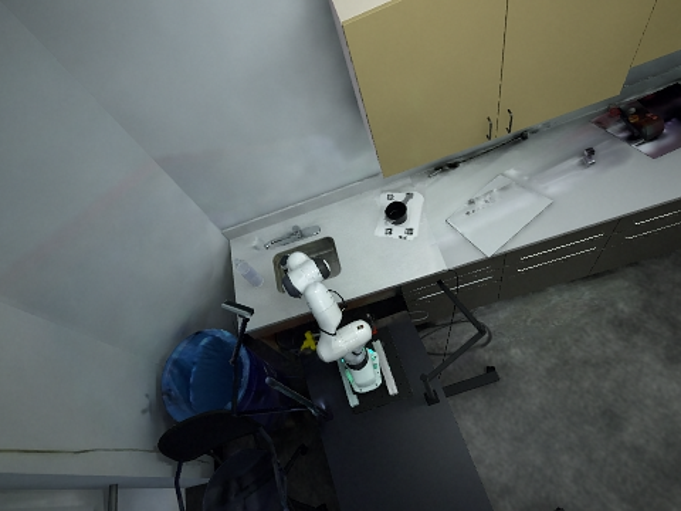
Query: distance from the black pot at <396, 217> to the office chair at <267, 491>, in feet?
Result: 5.4
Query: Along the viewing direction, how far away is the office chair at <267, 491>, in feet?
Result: 7.5
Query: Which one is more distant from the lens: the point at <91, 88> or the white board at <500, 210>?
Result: white board at <500, 210>
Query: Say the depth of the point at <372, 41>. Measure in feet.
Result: 4.4
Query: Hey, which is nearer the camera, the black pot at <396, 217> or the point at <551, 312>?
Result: black pot at <396, 217>
